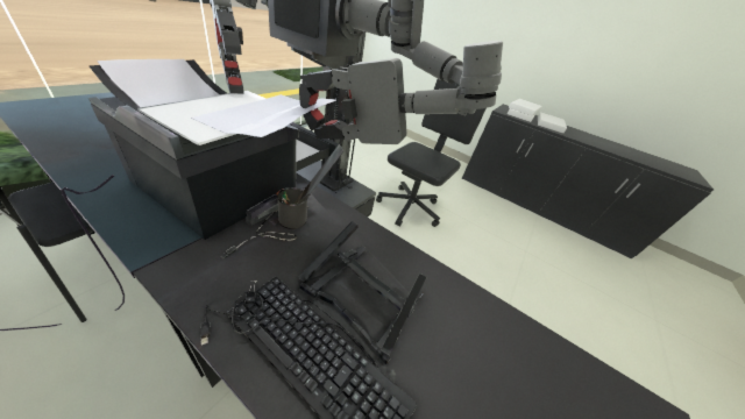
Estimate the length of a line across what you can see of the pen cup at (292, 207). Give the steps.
Physical size ≈ 13.2 cm
Endpoints: (292, 187), (292, 229)
Size in pixels = 229 - 187 = 42 px
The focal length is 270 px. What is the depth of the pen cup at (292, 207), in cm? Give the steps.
Depth = focal length * physical size / size in pixels = 270 * 13.2 / 42 = 84.9 cm
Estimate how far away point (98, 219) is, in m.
0.73
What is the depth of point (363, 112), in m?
0.62
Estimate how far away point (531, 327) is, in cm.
71.7
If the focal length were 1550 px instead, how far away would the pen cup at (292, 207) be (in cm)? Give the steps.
Depth = focal length * physical size / size in pixels = 1550 * 13.2 / 42 = 487.1 cm
